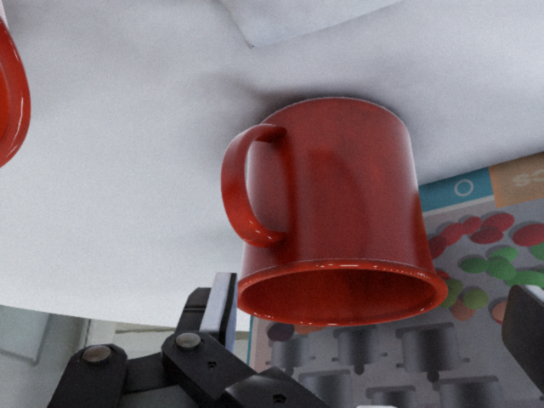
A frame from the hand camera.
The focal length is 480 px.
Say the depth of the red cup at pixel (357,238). Approximately 177 millimetres.
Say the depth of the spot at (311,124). Approximately 204 millimetres.
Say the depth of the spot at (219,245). Approximately 364 millimetres.
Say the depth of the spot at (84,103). Approximately 219 millimetres.
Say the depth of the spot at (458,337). Approximately 235 millimetres.
